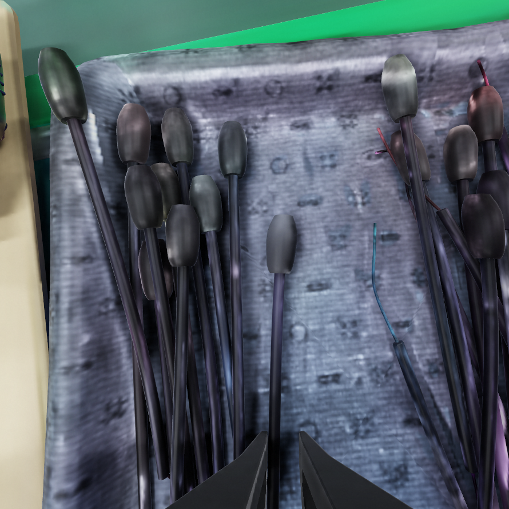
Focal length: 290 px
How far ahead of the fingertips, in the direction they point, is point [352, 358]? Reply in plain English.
Roughly 6mm ahead of the tips.
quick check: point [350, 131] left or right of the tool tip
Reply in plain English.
Right, no doubt.
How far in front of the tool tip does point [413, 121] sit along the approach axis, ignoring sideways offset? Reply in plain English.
About 20mm along the axis.
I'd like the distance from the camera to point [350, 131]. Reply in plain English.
The camera is 150mm from point [350, 131].
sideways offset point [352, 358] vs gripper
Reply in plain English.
Best guess: 32mm to the right.
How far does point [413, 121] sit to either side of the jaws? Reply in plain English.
About 69mm to the right.
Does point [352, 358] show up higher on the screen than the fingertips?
Yes.
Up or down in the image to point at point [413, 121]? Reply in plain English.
Up in the wrist-cam view.
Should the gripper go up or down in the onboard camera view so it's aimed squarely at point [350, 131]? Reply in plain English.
Up in the wrist-cam view.
